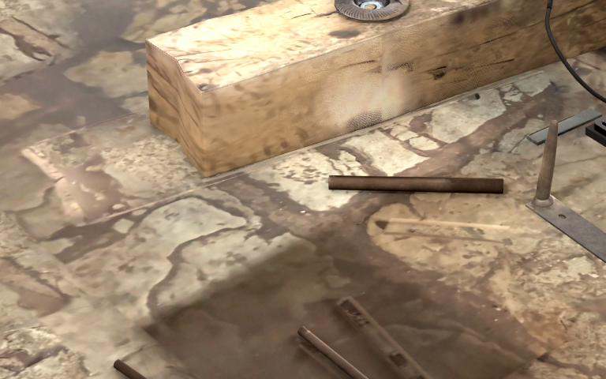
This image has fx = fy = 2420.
Work out how far the power cord at <588, 89> is from the camera's viewpoint. (in feet)
11.6ft
Estimate the camera's range to the brown metal rod at <344, 182>. (in feet)
11.2ft
From where this photo was taken, how far away is the metal bracket at <585, 235>? (in feet)
10.9ft
Report the depth value at the flat metal bar at <562, 129>. (in feet)
11.7ft
